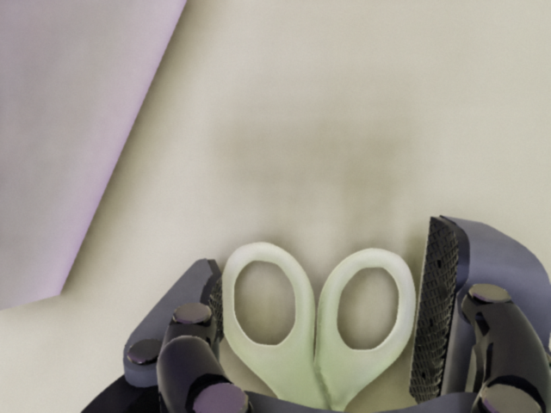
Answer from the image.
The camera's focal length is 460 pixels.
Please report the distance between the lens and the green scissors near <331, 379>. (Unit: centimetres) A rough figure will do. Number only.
14
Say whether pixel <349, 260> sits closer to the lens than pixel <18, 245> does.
no
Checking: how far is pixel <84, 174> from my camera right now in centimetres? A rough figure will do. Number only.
14
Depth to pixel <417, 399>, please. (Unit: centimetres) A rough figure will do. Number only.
14
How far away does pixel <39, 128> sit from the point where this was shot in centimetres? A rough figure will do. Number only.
11
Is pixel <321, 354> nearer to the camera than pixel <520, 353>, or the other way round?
pixel <520, 353>
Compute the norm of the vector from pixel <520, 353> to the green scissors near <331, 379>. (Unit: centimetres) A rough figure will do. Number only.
8
